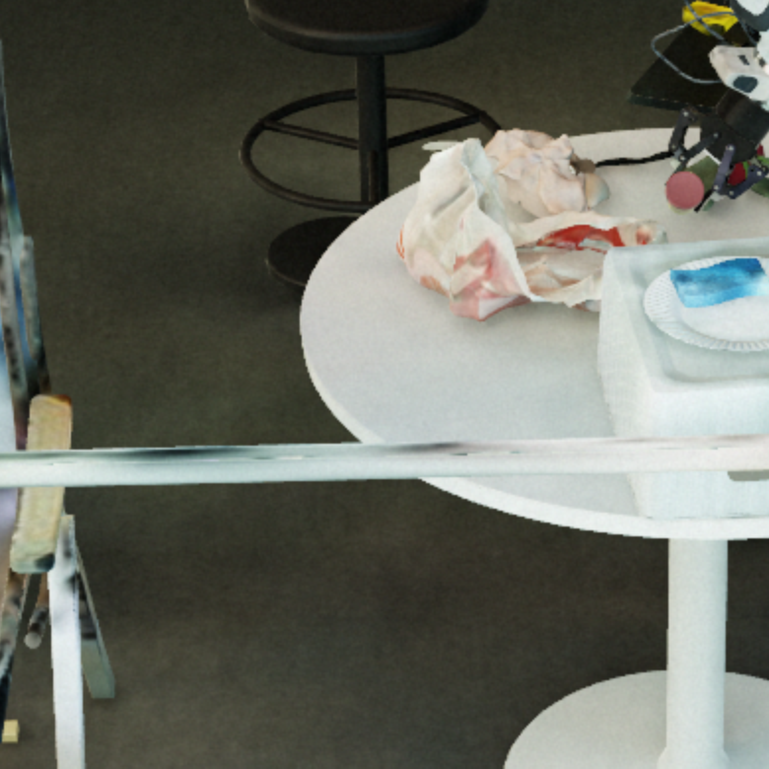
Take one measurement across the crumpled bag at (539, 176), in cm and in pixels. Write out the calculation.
Real size ≈ 10.7 cm
Endpoints: (512, 200), (573, 148)
Apparent size = √((573 - 512)² + (200 - 148)²) = 80 px
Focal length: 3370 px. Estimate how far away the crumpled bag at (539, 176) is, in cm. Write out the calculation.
Depth = focal length · real size / apparent size = 3370 · 10.7 / 80 = 450.7 cm
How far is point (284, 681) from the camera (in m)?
4.854
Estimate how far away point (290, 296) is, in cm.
585.6
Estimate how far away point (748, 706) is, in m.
4.734
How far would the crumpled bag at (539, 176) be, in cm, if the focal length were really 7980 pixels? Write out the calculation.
Depth = focal length · real size / apparent size = 7980 · 10.7 / 80 = 1067.3 cm
